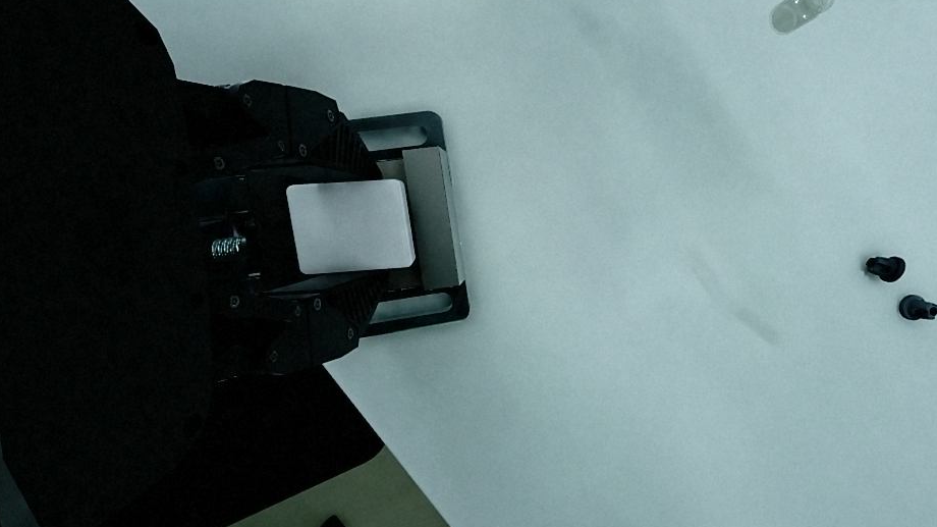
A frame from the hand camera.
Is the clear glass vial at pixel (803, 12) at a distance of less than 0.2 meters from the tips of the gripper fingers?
no

